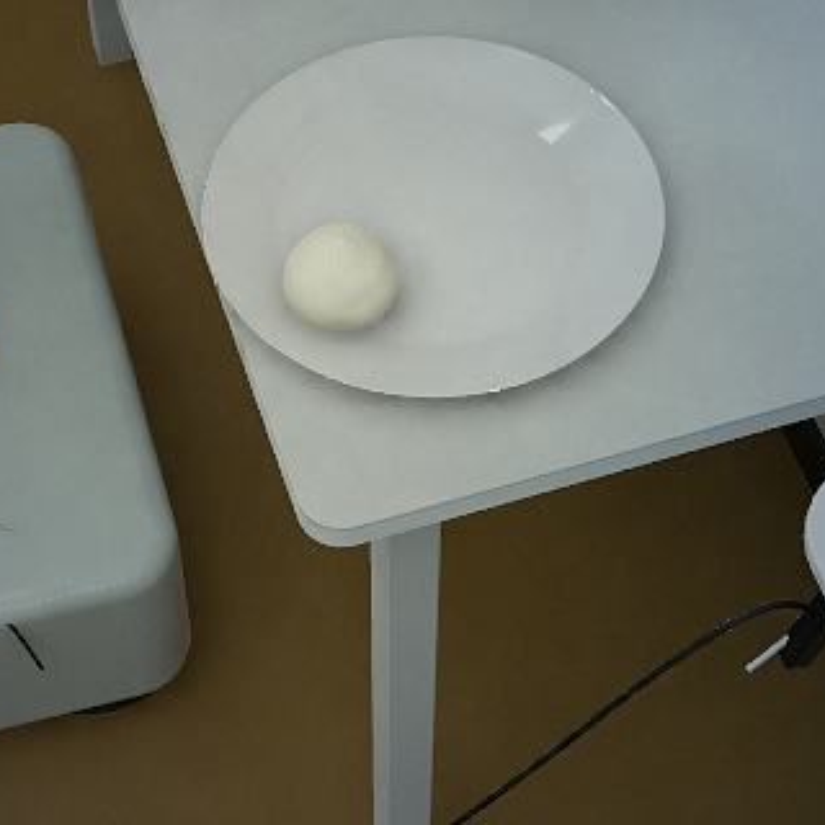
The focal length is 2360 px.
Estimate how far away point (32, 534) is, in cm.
209.3
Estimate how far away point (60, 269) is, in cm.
226.1
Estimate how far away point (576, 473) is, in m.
1.536
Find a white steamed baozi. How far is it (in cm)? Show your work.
Pixel: (333, 282)
Opposite edges: (284, 275), (398, 275)
Span in the image = 398 - 284 = 114 px
Actual span ≈ 7.7 cm
Depth = focal length × actual span / span in the image = 2360 × 7.7 / 114 = 159.4 cm
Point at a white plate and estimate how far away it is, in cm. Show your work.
Pixel: (509, 230)
Opposite edges: (201, 216), (665, 216)
Span in the image = 665 - 201 = 464 px
Actual span ≈ 31.7 cm
Depth = focal length × actual span / span in the image = 2360 × 31.7 / 464 = 161.2 cm
